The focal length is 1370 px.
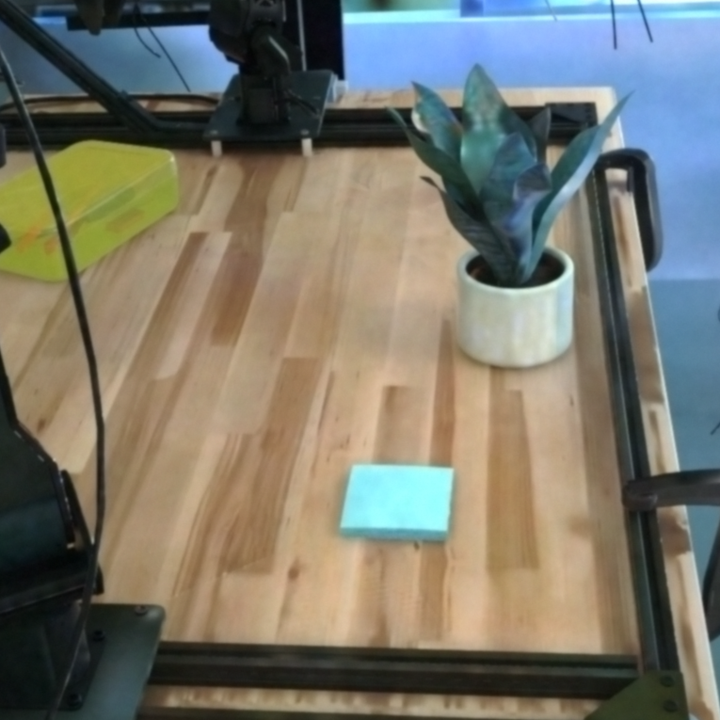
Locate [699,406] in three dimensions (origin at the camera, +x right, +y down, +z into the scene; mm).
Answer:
(635, 86, 2560)

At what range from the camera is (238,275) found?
4.350 ft

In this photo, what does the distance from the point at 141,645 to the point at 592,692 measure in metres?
0.277

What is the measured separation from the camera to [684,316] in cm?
284.9

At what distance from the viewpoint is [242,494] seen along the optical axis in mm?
1021

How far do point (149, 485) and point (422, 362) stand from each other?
0.879ft

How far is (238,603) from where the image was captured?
0.916 m

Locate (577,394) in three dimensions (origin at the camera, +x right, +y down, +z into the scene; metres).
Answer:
(0.177, 0.028, 1.116)

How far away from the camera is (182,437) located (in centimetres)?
109.0

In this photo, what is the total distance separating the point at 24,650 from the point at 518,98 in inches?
43.67

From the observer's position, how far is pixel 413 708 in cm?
82.7

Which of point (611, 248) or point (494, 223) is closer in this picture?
point (494, 223)

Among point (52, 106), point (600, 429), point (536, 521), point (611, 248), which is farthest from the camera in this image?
point (52, 106)

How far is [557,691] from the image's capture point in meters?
0.825

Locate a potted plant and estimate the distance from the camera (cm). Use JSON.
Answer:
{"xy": [520, 301], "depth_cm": 111.9}

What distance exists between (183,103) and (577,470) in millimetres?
908

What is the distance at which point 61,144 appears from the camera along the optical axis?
1621mm
